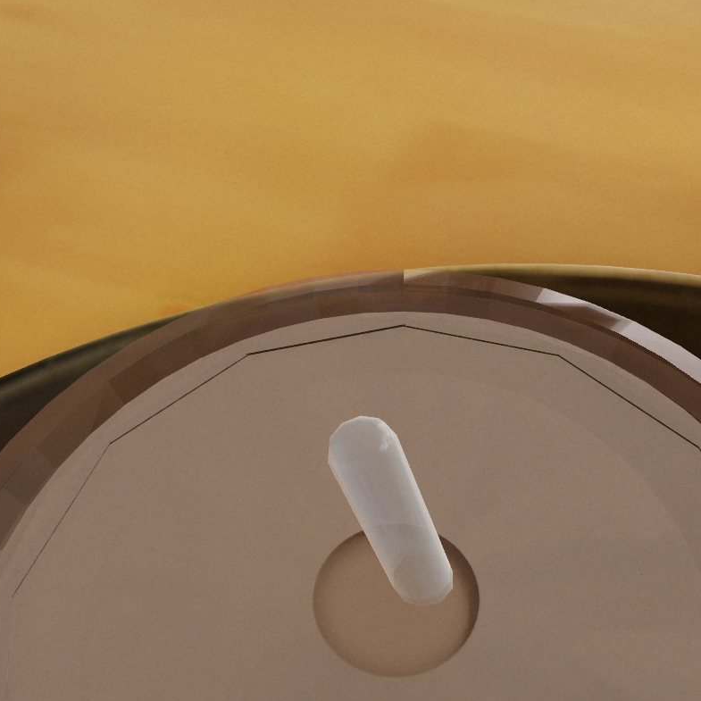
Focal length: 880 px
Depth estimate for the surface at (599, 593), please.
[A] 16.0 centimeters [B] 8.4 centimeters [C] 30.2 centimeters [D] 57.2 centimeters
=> [B]
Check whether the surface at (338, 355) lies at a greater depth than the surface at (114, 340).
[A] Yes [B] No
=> [B]
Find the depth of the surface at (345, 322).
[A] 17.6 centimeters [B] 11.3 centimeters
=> [B]
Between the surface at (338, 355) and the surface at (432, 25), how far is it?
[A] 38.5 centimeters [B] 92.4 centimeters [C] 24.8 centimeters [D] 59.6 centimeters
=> [C]
